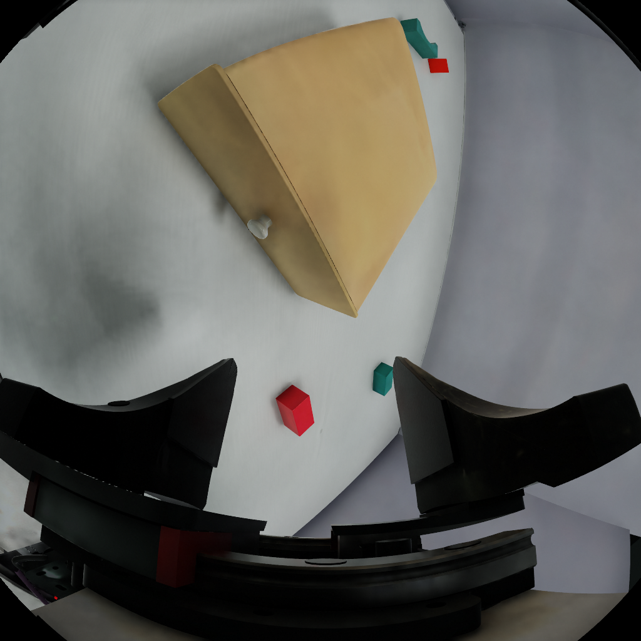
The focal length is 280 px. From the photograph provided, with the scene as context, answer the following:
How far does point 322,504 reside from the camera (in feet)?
1.72

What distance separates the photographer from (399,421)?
0.74m

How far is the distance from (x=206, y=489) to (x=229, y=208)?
0.549ft

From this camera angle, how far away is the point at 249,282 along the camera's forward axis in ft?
0.68

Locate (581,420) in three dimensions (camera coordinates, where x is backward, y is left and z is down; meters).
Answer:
(-0.029, -0.041, 0.016)

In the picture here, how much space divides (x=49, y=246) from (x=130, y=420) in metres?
0.11

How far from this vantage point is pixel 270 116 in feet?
0.33

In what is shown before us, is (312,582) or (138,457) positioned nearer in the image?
(312,582)

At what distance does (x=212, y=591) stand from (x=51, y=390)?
171 millimetres

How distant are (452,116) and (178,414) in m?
0.61

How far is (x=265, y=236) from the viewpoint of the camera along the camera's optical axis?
0.527 feet

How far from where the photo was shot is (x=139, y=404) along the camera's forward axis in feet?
0.24

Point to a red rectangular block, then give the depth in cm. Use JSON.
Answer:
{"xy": [303, 416], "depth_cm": 28.3}

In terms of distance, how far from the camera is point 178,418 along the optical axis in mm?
87

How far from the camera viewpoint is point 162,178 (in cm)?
13.1

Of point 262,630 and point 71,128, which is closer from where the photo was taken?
point 262,630

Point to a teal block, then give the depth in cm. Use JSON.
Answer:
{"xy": [431, 49], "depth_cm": 23.9}

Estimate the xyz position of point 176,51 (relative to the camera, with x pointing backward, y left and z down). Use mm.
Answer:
(-96, 85, -158)

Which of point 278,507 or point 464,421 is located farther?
point 278,507

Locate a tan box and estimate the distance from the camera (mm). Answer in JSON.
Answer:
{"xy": [345, 119], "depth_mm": 133}
